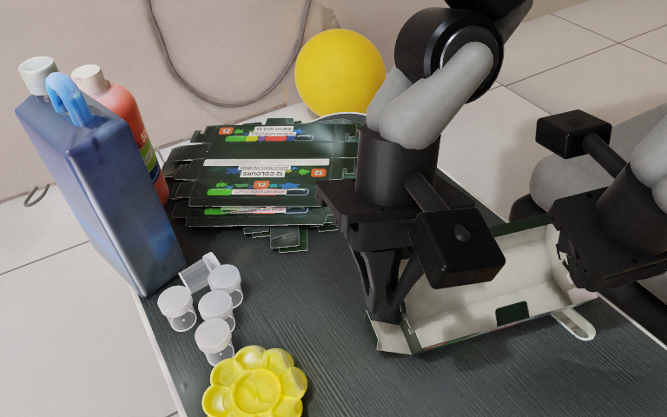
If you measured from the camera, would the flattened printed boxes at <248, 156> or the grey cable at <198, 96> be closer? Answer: The flattened printed boxes.
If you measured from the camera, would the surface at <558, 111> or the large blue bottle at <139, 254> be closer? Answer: The large blue bottle at <139, 254>.
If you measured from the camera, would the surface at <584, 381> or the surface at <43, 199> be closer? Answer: The surface at <584, 381>.
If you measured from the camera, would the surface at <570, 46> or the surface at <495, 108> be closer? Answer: The surface at <495, 108>.
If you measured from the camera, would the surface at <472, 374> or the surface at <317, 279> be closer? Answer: The surface at <472, 374>.
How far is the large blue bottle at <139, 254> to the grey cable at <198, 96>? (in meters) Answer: 0.673 meters.
